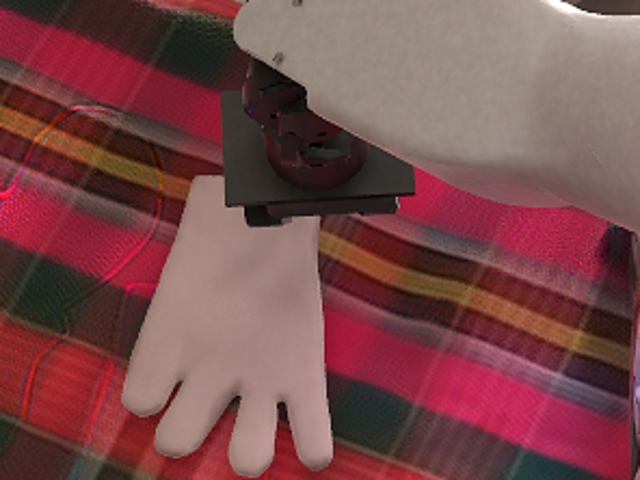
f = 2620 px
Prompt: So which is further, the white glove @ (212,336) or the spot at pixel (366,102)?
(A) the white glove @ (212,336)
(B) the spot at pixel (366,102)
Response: A

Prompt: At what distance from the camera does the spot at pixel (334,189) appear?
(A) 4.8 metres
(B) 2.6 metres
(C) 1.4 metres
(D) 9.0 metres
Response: C

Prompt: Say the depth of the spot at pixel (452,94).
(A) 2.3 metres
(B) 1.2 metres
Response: B

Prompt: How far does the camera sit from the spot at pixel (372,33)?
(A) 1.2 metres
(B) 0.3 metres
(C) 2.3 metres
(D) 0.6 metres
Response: A

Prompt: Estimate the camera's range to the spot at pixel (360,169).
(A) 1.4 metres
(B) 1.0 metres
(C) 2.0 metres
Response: A

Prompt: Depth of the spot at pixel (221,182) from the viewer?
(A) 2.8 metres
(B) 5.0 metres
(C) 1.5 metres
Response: C

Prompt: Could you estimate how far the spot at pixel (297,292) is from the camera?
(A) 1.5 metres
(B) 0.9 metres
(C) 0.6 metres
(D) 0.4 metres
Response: A

